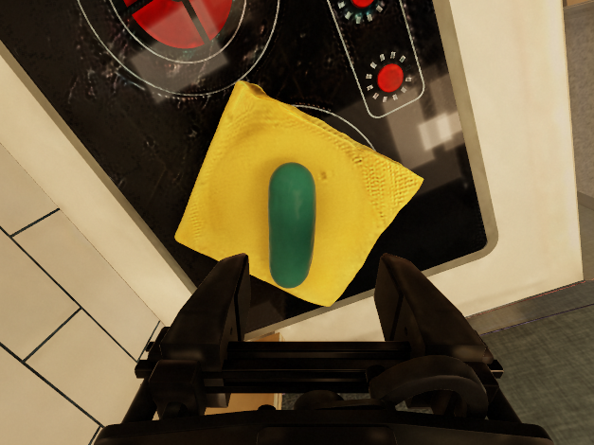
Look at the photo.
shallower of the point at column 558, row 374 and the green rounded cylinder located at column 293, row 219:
The green rounded cylinder located at column 293, row 219
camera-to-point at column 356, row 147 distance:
0.15 metres
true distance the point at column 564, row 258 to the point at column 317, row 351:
0.19 metres
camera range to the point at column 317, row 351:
0.09 metres
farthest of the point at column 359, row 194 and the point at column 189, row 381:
The point at column 359, row 194
